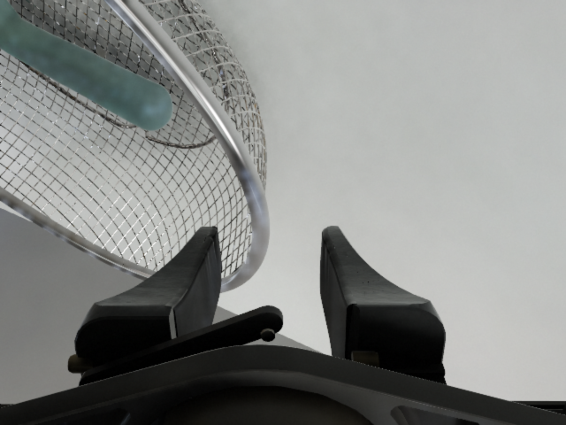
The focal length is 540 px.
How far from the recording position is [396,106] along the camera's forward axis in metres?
0.216

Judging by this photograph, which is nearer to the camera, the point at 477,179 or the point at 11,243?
the point at 477,179

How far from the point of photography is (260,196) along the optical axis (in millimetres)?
185

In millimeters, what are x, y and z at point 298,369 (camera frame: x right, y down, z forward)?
(3, 30, 104)

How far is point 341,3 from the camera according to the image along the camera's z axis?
19.4 centimetres

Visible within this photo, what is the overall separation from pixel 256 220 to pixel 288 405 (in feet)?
0.324

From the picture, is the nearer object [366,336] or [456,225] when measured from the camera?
[366,336]

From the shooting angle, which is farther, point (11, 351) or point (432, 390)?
point (11, 351)

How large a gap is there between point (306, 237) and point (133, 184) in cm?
13.5

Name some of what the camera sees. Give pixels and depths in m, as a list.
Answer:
- silver wire mesh basket (259,217): 0.192 m

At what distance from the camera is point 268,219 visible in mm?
196

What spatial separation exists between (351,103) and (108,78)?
112 millimetres

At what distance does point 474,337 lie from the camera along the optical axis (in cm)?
30.9

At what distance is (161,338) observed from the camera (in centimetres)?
12.7

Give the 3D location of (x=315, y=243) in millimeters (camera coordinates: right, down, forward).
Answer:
(19, 18, 317)

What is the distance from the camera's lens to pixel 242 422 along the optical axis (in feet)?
0.320

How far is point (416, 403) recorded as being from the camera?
10.7 centimetres

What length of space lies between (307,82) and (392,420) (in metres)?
0.155
